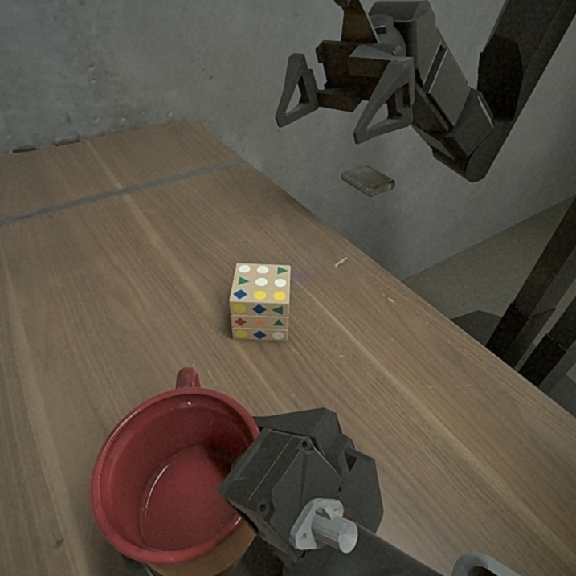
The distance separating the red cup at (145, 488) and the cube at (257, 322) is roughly 171 millimetres.
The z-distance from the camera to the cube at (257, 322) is 389 millimetres.
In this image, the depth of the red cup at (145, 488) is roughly 265 millimetres.
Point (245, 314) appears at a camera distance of 381 millimetres.
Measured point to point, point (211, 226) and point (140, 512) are 377 millimetres apart.
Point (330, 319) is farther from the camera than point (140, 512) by 178 millimetres.
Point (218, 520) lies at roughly 256 millimetres from the camera.
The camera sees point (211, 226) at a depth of 555 millimetres.
